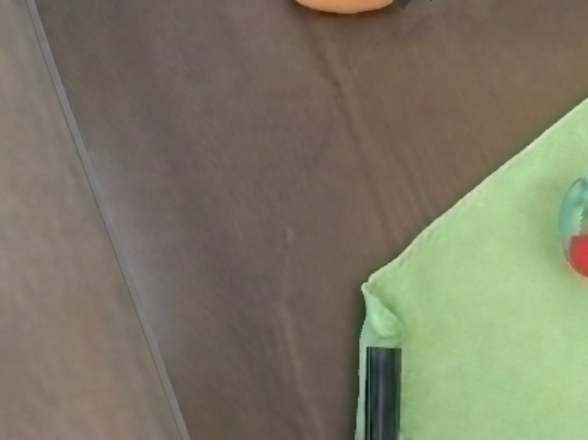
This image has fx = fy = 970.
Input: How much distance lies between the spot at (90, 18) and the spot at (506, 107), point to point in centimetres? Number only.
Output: 19
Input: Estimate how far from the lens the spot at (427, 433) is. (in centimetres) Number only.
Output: 40
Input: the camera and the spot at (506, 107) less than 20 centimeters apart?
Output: no
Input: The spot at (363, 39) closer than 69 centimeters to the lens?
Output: yes
